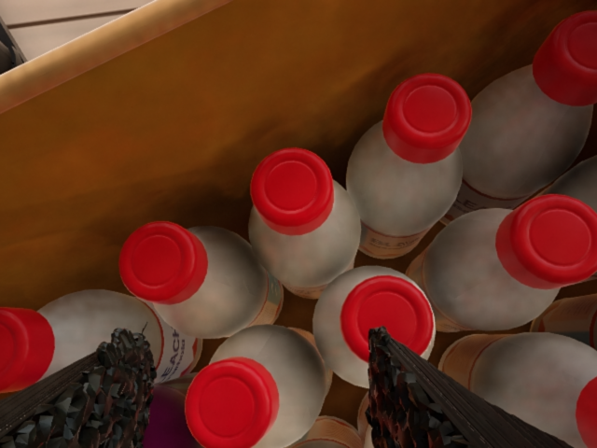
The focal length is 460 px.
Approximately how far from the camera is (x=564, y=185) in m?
0.210

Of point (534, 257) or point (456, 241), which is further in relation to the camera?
point (456, 241)

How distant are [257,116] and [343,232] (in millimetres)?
62

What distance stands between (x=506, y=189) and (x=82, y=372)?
206mm

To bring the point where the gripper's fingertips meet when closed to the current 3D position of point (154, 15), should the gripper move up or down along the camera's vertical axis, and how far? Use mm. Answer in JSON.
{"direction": "up", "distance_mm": 76}

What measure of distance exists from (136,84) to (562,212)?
131 millimetres

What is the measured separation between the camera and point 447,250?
196mm

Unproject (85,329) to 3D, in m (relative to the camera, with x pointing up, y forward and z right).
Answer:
(-0.043, 0.186, -0.087)

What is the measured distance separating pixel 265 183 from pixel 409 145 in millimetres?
51

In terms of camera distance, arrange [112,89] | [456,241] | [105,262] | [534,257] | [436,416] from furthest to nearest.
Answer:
[105,262], [456,241], [534,257], [112,89], [436,416]

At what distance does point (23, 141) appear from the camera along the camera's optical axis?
11.9 cm

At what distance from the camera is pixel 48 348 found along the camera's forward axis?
0.161 m

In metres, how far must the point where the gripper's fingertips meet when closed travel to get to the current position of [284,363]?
0.086

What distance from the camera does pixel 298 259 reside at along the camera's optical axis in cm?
19.2

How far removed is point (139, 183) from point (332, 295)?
8.8 centimetres

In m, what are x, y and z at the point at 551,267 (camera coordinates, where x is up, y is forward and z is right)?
(-0.013, 0.141, 0.076)

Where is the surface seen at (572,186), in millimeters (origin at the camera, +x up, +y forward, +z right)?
(16, 204, 119)

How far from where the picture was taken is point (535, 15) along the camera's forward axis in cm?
19.8

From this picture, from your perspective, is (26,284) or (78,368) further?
(26,284)

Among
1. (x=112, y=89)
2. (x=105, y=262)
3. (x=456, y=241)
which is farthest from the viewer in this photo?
(x=105, y=262)

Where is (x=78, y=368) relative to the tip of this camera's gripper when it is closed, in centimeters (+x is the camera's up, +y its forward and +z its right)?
(0.5, -2.5, -2.7)

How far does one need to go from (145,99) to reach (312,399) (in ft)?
0.435

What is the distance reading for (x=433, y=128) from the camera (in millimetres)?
157

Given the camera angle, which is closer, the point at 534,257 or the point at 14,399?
the point at 14,399

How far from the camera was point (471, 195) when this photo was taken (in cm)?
24.9

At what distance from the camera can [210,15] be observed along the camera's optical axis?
0.112 metres

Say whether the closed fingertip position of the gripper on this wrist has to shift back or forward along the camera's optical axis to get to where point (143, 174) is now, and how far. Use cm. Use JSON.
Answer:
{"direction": "forward", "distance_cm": 6.4}
